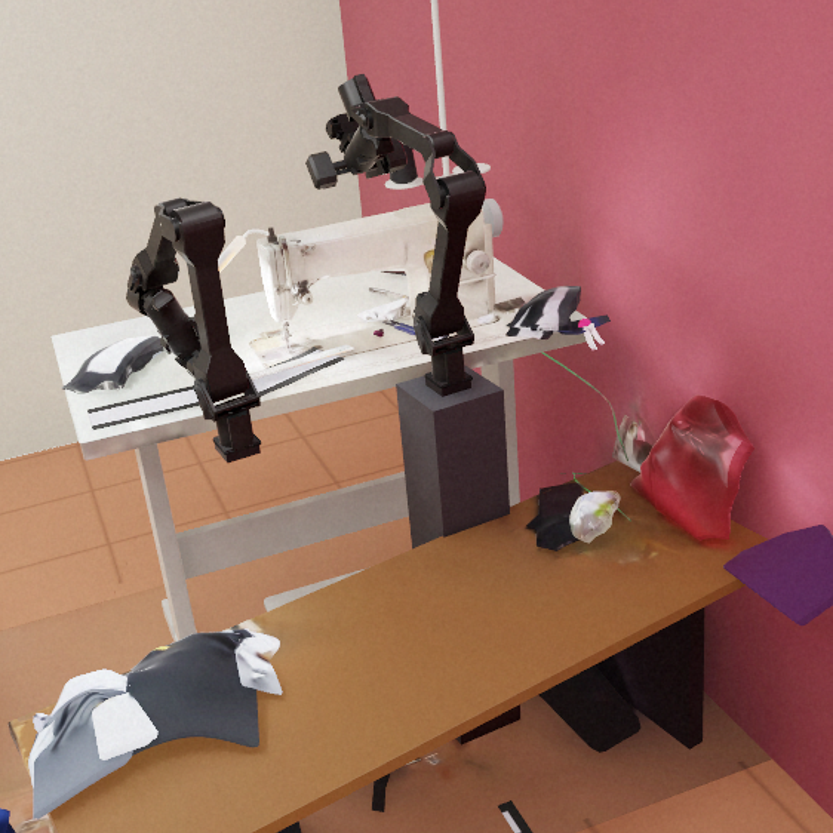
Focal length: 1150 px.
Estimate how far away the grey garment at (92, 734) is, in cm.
151.8
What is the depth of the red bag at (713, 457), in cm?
195.2
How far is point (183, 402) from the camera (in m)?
2.081
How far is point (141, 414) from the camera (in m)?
2.054
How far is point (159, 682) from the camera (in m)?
1.682
